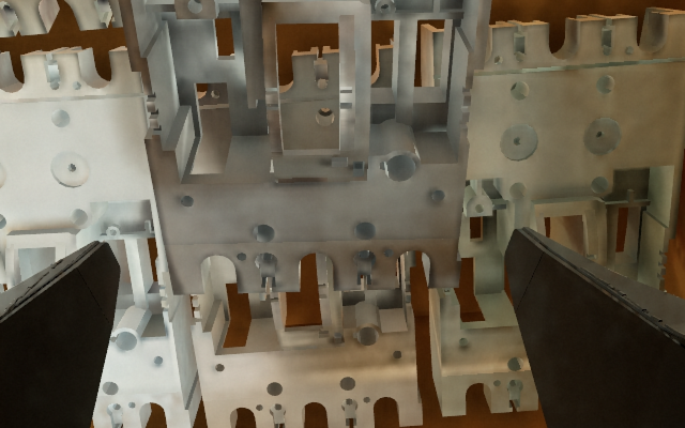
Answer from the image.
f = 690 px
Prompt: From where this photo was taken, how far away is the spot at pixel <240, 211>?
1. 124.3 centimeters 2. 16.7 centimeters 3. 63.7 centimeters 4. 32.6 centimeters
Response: 2.

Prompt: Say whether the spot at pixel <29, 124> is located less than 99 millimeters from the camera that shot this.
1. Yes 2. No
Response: 2.

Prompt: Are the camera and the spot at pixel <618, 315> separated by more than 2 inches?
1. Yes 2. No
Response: 1.

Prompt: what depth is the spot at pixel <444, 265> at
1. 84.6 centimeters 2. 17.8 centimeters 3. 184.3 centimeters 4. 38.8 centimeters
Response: 2.

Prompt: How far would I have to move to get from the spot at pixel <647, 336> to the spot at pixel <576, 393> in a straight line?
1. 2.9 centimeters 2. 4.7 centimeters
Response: 1.

